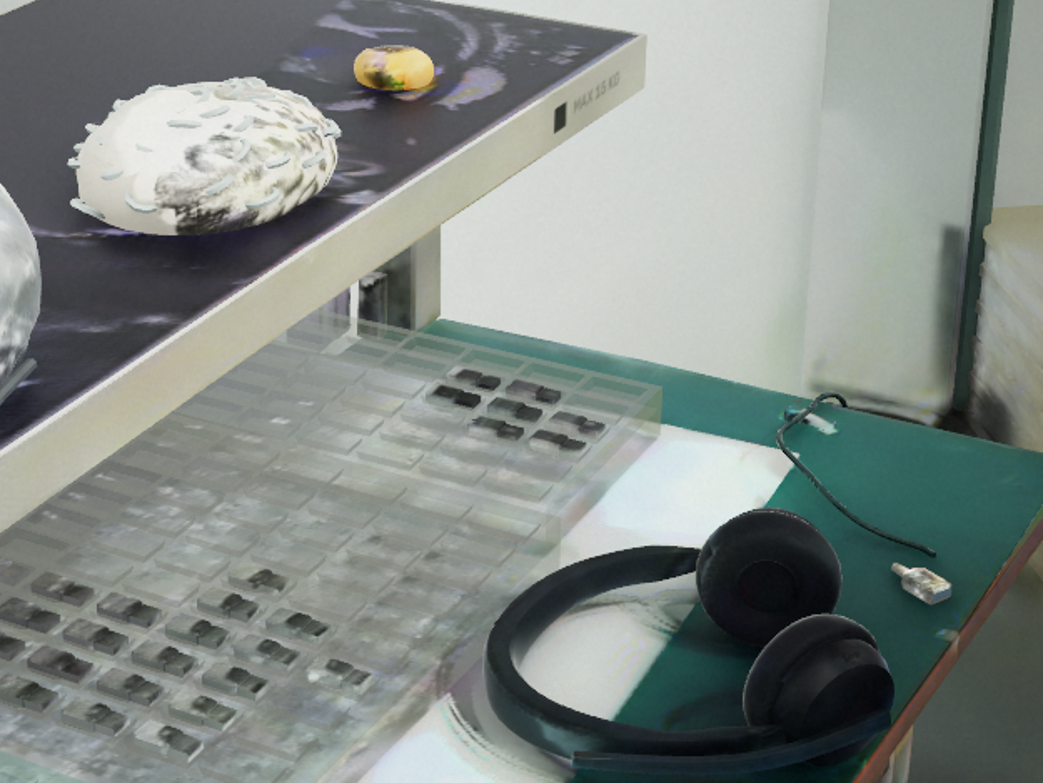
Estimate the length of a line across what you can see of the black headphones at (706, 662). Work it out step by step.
Real size ≈ 16.4 cm
Edge pixels: (504, 722), (852, 619)
Size in the image = √((852 - 504)² + (722 - 619)²) = 363 px
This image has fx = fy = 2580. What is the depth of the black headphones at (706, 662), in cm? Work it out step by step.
Distance = focal length · real size / size in the image = 2580 · 16.4 / 363 = 116.6 cm
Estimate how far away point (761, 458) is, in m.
1.44
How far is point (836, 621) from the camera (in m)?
1.16
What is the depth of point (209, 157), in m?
1.19
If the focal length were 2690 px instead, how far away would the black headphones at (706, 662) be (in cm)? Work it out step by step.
Distance = focal length · real size / size in the image = 2690 · 16.4 / 363 = 121.5 cm
